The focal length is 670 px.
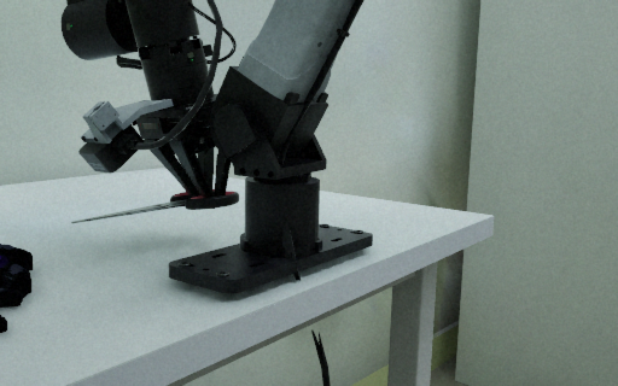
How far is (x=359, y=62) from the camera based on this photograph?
157.0 cm

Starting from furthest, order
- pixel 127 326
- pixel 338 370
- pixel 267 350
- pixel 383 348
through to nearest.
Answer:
1. pixel 383 348
2. pixel 338 370
3. pixel 267 350
4. pixel 127 326

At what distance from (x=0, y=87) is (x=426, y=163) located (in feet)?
4.023

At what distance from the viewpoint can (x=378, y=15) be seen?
1607 mm

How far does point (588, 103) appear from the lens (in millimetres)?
1671

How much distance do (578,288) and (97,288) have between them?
4.995 ft

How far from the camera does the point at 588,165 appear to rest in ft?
5.536

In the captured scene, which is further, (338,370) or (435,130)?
(435,130)

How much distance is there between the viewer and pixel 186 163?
0.599 meters

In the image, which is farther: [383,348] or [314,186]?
[383,348]

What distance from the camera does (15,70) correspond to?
0.935 meters

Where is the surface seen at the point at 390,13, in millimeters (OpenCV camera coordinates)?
(201, -442, 1647)

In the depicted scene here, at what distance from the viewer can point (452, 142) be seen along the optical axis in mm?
1988

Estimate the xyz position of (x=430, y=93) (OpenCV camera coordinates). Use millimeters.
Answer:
(336, -276, 1850)

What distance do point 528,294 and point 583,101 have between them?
1.761 feet

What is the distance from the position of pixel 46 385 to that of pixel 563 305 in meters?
1.654

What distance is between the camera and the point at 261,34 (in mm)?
515

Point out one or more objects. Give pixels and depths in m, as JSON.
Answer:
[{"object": "red handled scissors", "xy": [187, 203], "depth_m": 0.608}]
